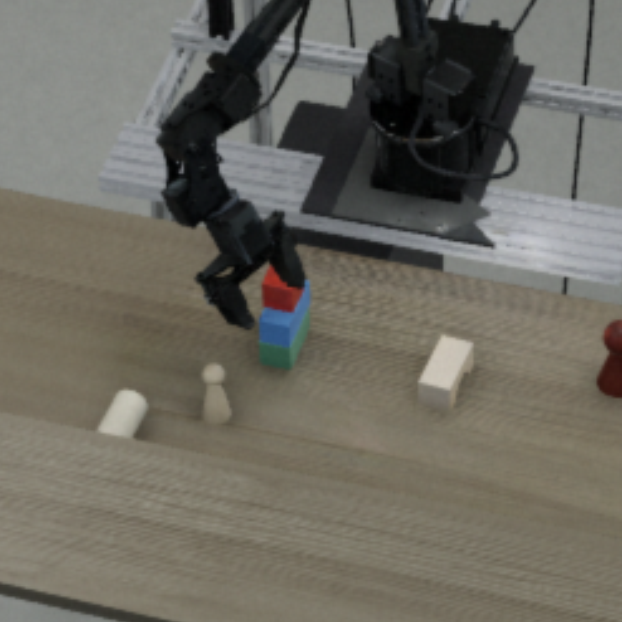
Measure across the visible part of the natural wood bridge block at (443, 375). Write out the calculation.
Actual span ≈ 6.9 cm
Endpoints: (428, 407), (462, 340)
Apparent span = √((462 − 428)² + (407 − 340)²) = 75 px
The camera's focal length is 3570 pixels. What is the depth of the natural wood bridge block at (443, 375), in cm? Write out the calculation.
Depth = focal length × actual span / apparent span = 3570 × 6.9 / 75 = 328.4 cm
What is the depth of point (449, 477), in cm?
309.4
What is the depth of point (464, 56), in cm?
334.5
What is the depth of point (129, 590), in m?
2.883
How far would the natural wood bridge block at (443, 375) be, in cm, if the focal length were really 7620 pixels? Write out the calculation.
Depth = focal length × actual span / apparent span = 7620 × 6.9 / 75 = 701.0 cm
